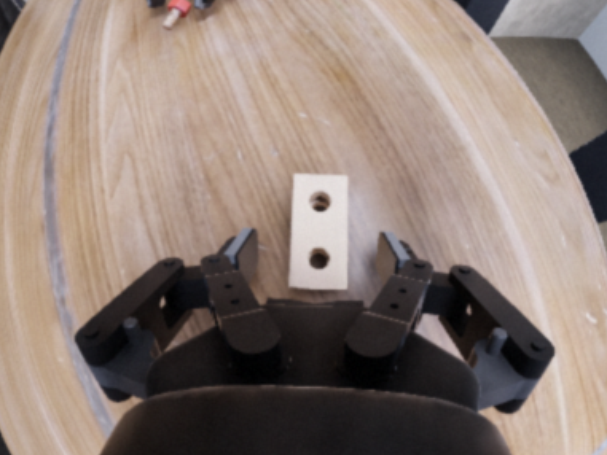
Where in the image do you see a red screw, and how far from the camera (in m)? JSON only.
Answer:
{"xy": [180, 5], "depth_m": 0.206}

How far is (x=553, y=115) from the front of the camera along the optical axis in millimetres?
1115

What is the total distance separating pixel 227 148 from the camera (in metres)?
0.192

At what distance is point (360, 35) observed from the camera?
20.8 cm

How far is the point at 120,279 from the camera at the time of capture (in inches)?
7.03

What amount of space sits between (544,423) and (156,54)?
1.598 feet

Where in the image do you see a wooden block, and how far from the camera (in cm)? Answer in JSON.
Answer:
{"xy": [303, 234], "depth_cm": 14.8}

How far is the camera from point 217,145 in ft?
0.633

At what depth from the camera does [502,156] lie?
18.2 centimetres

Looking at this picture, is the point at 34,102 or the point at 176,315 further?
the point at 34,102

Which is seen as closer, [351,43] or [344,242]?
[344,242]

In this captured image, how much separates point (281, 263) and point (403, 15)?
0.258 metres

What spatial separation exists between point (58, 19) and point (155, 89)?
0.372 m

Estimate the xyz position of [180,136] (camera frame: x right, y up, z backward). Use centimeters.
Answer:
(-9.4, 6.8, -19.6)

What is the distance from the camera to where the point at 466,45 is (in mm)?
204

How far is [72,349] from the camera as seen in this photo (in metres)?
0.169

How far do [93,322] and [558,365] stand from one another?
0.295 metres

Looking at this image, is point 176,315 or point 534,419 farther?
point 534,419

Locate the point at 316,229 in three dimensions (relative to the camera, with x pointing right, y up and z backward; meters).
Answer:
(0.007, -0.001, -0.148)
